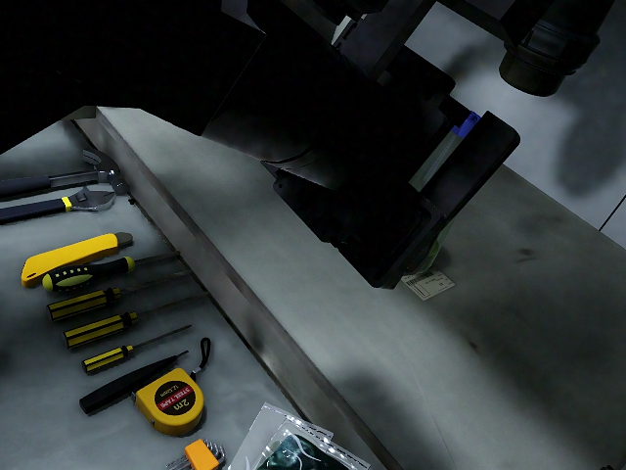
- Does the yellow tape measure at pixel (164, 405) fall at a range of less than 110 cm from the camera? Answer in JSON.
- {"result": true}
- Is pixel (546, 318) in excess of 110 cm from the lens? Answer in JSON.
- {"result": false}
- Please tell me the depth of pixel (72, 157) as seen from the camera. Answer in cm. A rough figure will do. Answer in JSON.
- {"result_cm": 84}
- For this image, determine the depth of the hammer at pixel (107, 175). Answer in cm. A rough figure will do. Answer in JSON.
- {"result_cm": 80}
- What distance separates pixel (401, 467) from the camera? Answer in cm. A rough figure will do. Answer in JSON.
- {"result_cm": 45}
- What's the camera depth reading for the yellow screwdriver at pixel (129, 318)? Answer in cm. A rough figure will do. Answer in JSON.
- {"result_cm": 62}
